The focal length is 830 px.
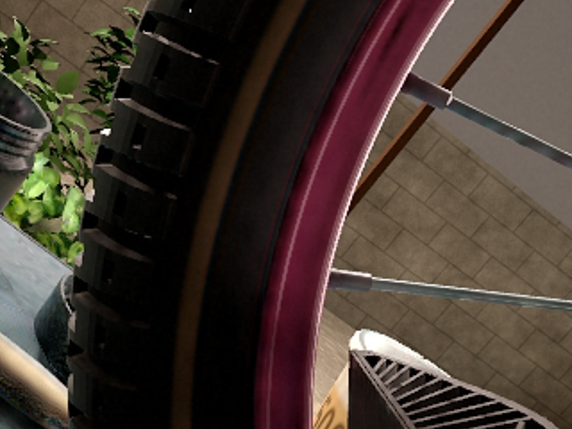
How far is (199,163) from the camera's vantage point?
15.4 cm

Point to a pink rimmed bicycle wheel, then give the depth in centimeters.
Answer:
[261, 183], 15.9 centimeters

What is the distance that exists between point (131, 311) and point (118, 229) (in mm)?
16

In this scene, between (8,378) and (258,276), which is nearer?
(258,276)

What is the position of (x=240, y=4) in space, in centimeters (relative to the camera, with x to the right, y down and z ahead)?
(-0.8, -3.7, 14.9)

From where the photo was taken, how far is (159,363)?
159 mm

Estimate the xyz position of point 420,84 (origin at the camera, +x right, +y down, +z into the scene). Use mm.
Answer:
(27, -26, 176)

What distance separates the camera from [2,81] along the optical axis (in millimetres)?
396

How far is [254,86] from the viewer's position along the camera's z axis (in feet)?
0.501

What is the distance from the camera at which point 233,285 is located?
0.161 meters

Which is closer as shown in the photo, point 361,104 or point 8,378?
point 361,104

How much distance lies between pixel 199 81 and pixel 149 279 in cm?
3.8

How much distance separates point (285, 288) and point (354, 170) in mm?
27

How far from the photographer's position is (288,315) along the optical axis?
0.170 m

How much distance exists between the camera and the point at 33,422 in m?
0.313

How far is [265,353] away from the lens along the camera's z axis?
169mm

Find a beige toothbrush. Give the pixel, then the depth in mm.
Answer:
[43, 401], 306 mm
